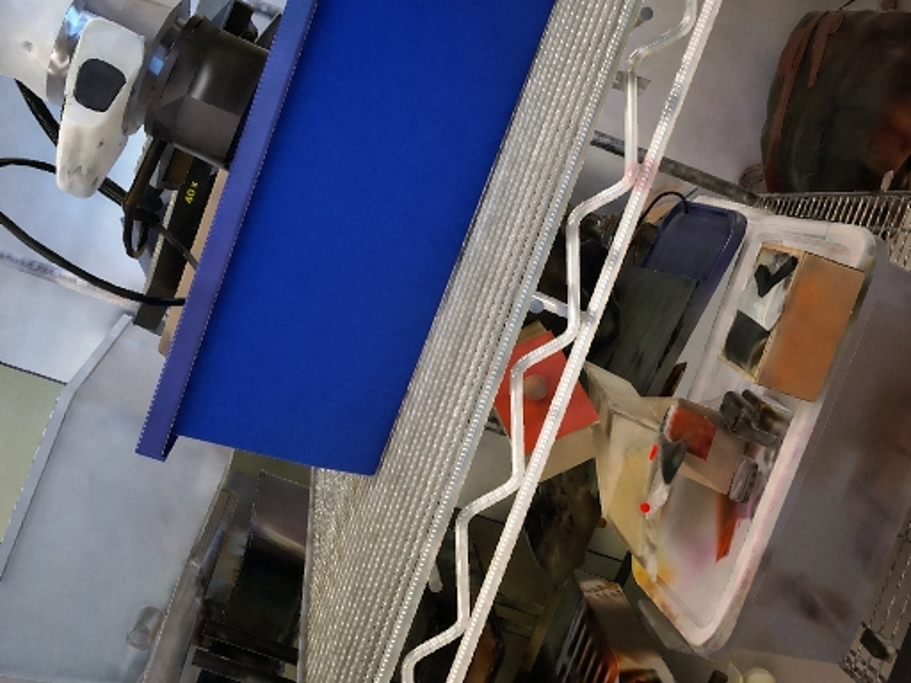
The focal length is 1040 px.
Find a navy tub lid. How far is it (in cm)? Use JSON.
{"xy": [714, 246], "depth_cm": 130.0}
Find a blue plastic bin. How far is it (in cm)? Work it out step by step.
Location: (395, 79)
Edge pixels: (224, 184), (455, 265)
Apparent size = √((455 − 224)² + (265 − 184)²) = 245 px
Actual size ≈ 13.6 cm
Distance = focal length × actual size / apparent size = 1040 × 13.6 / 245 = 57.7 cm
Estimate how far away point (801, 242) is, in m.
1.143
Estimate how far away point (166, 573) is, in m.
1.410
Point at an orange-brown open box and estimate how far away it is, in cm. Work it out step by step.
Location: (798, 358)
Edge pixels: (761, 385), (814, 254)
Apparent size = √((814 − 761)² + (385 − 254)²) = 141 px
Actual size ≈ 13.0 cm
Distance = focal length × actual size / apparent size = 1040 × 13.0 / 141 = 95.9 cm
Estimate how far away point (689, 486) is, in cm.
122.3
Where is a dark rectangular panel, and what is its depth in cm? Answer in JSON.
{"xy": [655, 294], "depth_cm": 140.1}
